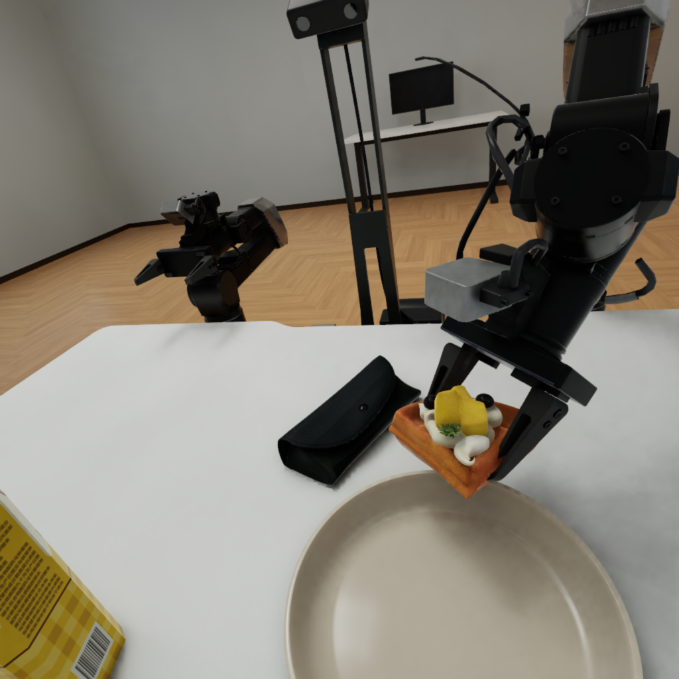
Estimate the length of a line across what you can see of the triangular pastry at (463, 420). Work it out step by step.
Physical span ≈ 6.9 cm
Endpoints: (427, 465), (486, 393)
Apparent span = sqrt((486 - 427)^2 + (465 - 393)^2) = 93 px
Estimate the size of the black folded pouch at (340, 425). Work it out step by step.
Physical span ≈ 15.6 cm
Endpoints: (296, 471), (394, 371)
Apparent span = sqrt((394 - 296)^2 + (471 - 371)^2) = 140 px
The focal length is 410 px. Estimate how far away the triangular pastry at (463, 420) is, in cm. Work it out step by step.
Distance from the camera = focal length * physical span / apparent span = 410 * 6.9 / 93 = 30.4 cm
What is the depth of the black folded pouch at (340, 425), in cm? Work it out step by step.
Distance from the camera = focal length * physical span / apparent span = 410 * 15.6 / 140 = 45.7 cm
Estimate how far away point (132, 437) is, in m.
0.514
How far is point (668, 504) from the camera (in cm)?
32.8
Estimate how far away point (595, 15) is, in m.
0.314
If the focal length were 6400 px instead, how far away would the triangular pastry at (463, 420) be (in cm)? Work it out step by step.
Distance from the camera = focal length * physical span / apparent span = 6400 * 6.9 / 93 = 474.8 cm
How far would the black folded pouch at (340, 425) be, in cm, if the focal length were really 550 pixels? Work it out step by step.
Distance from the camera = focal length * physical span / apparent span = 550 * 15.6 / 140 = 61.3 cm
